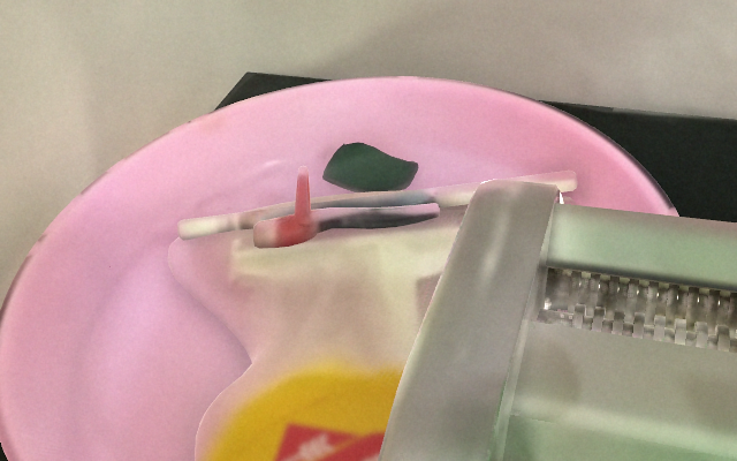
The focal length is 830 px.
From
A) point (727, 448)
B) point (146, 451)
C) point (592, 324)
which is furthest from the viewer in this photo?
point (146, 451)

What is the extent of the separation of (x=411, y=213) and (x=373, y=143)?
0.247ft

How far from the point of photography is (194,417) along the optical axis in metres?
0.294

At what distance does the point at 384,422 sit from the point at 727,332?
113mm

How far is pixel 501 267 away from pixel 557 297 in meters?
0.025

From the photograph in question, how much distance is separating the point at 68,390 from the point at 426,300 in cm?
13.5

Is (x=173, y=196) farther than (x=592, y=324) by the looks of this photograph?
Yes

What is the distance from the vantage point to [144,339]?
1.068 ft

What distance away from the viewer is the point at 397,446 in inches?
4.61

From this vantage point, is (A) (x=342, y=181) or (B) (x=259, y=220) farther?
(A) (x=342, y=181)

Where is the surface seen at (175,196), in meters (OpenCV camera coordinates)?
(-0.089, -0.016, 0.382)

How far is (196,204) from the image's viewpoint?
1.254 feet

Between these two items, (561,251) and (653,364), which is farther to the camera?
(561,251)

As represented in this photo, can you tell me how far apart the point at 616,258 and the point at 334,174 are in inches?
9.68

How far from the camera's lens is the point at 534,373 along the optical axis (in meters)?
0.133

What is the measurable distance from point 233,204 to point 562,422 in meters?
0.274

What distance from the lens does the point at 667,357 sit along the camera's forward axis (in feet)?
0.431

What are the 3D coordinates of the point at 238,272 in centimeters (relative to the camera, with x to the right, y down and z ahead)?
(-5.0, 1.6, 32.1)

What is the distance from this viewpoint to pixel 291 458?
0.223m

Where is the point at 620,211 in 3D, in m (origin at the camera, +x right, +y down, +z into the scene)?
(0.046, -0.003, 0.150)

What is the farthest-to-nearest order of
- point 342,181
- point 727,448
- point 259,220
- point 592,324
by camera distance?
point 342,181 → point 259,220 → point 592,324 → point 727,448

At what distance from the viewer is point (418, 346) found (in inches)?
5.02

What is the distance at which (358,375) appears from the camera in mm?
251
